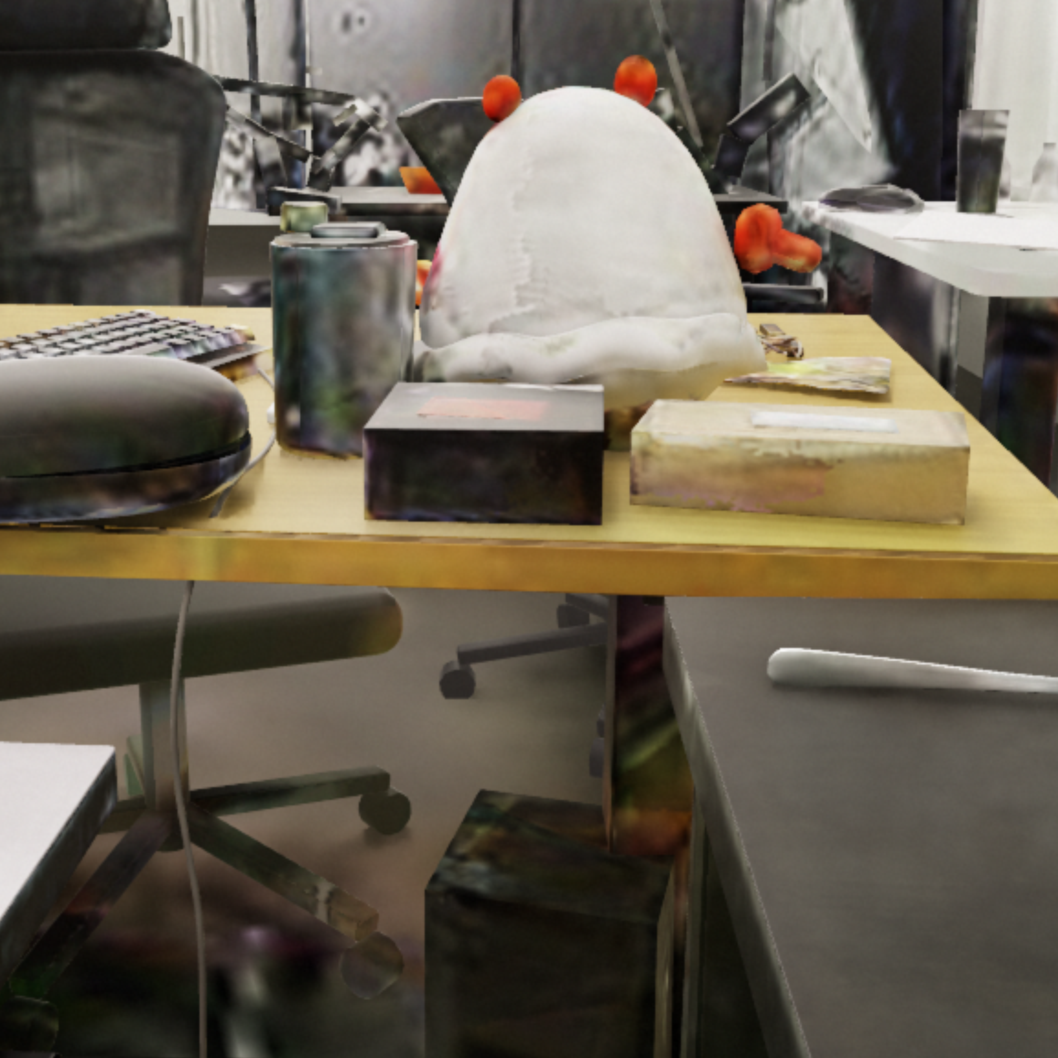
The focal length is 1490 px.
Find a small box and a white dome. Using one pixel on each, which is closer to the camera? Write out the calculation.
Small box: pixel (680, 473), depth ≈ 74.0 cm
White dome: pixel (551, 286), depth ≈ 81.9 cm
Comparison: 74.0 < 81.9
Closer to the camera: small box
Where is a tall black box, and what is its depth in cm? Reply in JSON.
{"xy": [524, 906], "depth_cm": 102.8}
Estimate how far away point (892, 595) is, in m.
0.681
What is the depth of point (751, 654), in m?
0.604
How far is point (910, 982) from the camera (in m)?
0.381
